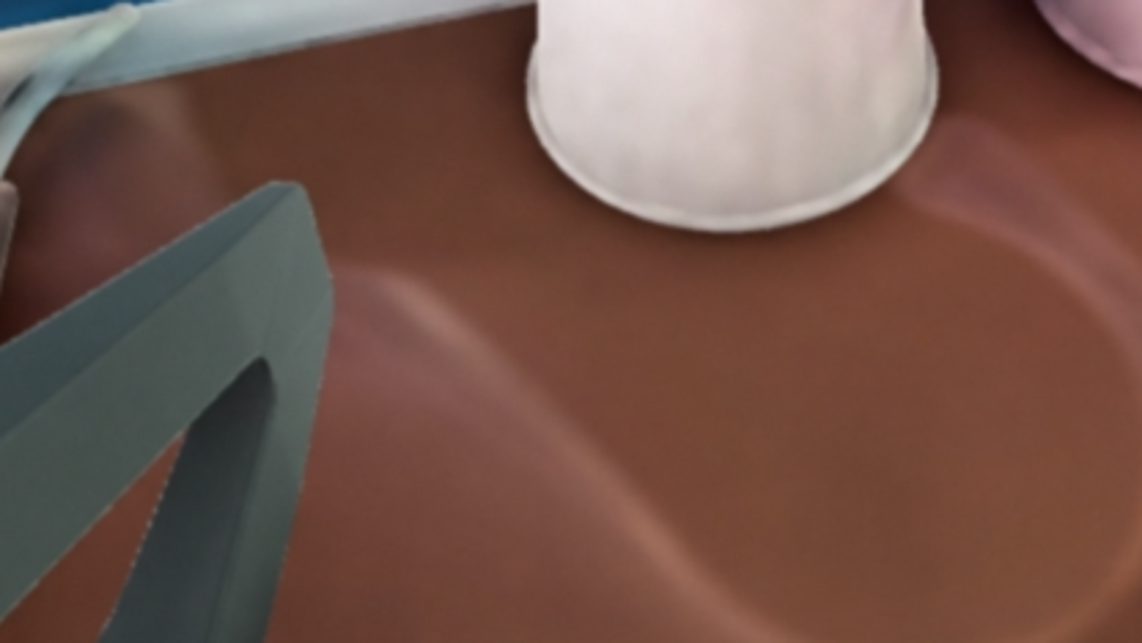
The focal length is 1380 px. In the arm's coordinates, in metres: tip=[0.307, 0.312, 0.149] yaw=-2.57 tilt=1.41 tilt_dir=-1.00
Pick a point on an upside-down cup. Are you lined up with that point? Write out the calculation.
Upside-down cup: at (698, 61)
Going straight down, the gripper lands at: (786, 623)
Error right in the picture ≈ -0.014 m
Error up in the picture ≈ 0.069 m
Picture right, in the arm's axes = (cos(yaw), sin(yaw)) = (cos(-2.57), sin(-2.57)) = (-0.841, -0.541)
Picture up, in the arm's axes = (-sin(yaw), cos(yaw)) = (0.541, -0.841)
Move = error right × picture right + error up × picture up = -0.014 × (-0.841, -0.541) + 0.069 × (0.541, -0.841) = (0.049, -0.050) m
Goal = tip + move = (0.307, 0.312) + (0.049, -0.050) = (0.356, 0.262) m
Distance to move = √(0.049² + (-0.050)²) = 0.070 m
Lined up (within 0.02 m)? 0.070 ≥ 0.02, so no
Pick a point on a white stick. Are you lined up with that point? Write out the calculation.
White stick: at (12, 127)
Going straight down, the gripper lands at: (786, 623)
Error right in the picture ≈ -0.129 m
Error up in the picture ≈ 0.080 m
Picture right, in the arm's axes = (cos(yaw), sin(yaw)) = (cos(-2.57), sin(-2.57)) = (-0.841, -0.541)
Picture up, in the arm's axes = (-sin(yaw), cos(yaw)) = (0.541, -0.841)
Move = error right × picture right + error up × picture up = -0.129 × (-0.841, -0.541) + 0.080 × (0.541, -0.841) = (0.152, 0.003) m
Goal = tip + move = (0.307, 0.312) + (0.152, 0.003) = (0.459, 0.315) m
Distance to move = √(0.152² + 0.003²) = 0.152 m
Lined up (within 0.02 m)? 0.152 ≥ 0.02, so no
